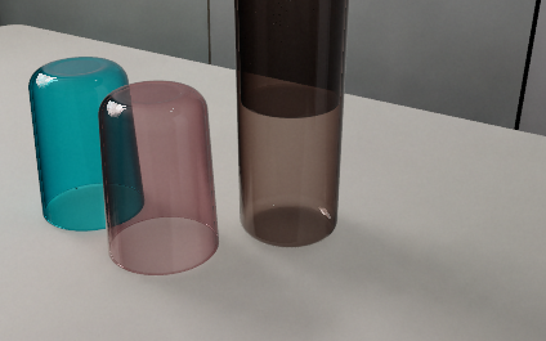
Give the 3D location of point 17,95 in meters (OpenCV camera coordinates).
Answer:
(-0.257, -0.075, 0.684)

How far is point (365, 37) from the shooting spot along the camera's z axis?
2.700ft

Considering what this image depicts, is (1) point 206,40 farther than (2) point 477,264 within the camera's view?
Yes

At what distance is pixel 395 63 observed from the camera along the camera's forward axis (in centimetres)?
81.7

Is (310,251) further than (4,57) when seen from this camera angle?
No

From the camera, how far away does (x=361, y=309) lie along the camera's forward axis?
380mm

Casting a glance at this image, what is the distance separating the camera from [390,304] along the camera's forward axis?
15.12 inches

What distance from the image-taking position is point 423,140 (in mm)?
585

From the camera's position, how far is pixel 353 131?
0.602m

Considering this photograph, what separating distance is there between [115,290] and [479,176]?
0.286 m

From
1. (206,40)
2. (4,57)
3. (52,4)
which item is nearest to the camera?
(4,57)

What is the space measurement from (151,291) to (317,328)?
0.098 m

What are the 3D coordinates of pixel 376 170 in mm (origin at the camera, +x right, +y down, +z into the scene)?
(80, 0, 534)

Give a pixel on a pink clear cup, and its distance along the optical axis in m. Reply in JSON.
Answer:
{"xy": [177, 237], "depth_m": 0.397}

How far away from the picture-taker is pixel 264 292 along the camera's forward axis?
39.3 centimetres

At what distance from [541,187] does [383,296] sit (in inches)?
7.45

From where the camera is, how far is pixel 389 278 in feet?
1.332

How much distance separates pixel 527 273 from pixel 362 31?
0.470 meters
